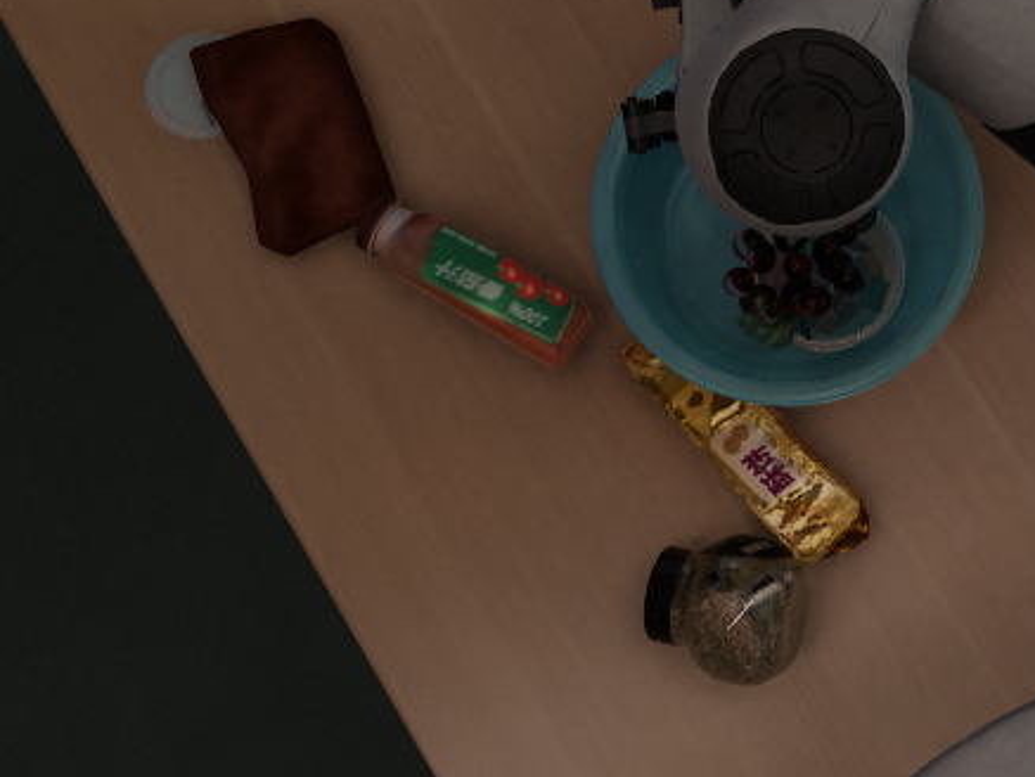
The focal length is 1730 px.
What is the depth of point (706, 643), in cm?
94.7
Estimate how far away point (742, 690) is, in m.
1.015
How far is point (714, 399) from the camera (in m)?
1.018
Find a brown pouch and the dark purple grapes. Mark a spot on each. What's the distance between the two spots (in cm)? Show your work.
Brown pouch: at (318, 145), depth ≈ 106.9 cm
Dark purple grapes: at (761, 323), depth ≈ 97.8 cm
Offset in the image plane ≈ 29.5 cm
Depth offset = 106.9 − 97.8 = 9.1 cm
Total distance = √(offset in the image plane² + depth offset²) = √(29.5² + 9.1²) = 30.9 cm
